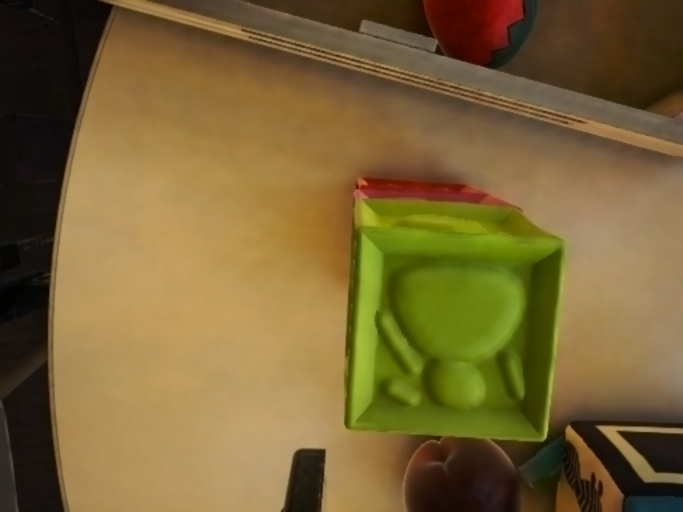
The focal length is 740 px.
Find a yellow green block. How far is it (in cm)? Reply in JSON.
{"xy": [463, 367], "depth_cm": 19.5}
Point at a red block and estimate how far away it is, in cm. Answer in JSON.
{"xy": [439, 188], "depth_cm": 33.0}
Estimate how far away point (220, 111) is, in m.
0.344
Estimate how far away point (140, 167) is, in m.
0.348
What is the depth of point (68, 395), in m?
0.366
